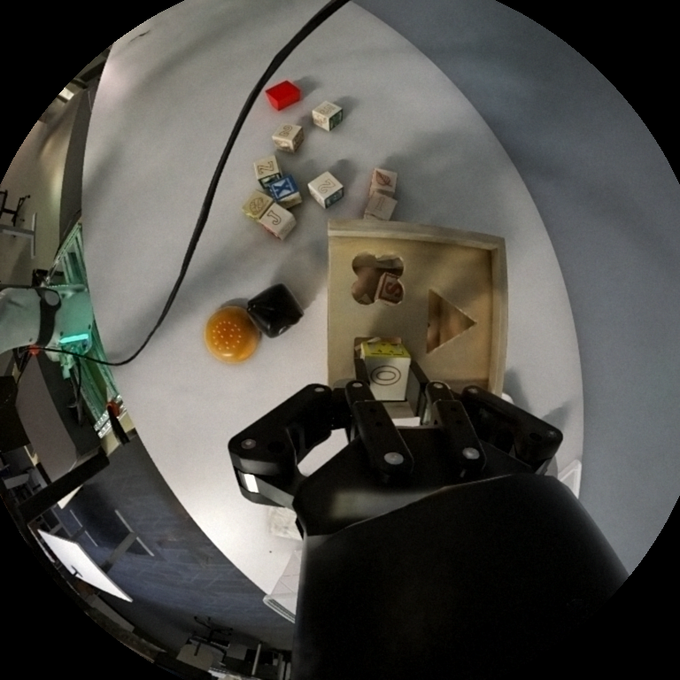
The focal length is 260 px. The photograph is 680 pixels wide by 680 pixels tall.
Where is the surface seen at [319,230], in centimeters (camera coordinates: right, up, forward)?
(-2.6, 13.6, 30.1)

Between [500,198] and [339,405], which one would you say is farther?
[500,198]

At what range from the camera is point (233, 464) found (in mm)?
76

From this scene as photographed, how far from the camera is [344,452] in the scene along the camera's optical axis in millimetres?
81

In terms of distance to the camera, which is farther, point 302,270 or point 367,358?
point 302,270

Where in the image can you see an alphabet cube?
(262, 203)

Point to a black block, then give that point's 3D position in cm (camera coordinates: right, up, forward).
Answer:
(284,310), at (-5.7, 3.1, 26.2)

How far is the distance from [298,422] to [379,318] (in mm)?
105

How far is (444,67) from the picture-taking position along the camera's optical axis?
0.26m

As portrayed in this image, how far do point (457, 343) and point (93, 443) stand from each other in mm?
846

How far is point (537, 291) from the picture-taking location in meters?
0.31

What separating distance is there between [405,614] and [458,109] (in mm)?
533

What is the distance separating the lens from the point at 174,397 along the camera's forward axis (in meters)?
0.32

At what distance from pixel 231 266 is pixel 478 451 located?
327 millimetres

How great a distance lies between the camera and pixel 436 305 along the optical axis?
295mm

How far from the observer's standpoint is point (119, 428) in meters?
0.41

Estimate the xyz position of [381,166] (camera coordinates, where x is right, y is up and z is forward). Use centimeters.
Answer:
(5.6, 23.5, 29.2)

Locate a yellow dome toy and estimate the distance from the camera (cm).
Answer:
(239, 343), 29.5 cm

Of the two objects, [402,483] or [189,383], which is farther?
[189,383]

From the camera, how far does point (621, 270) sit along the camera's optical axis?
182mm
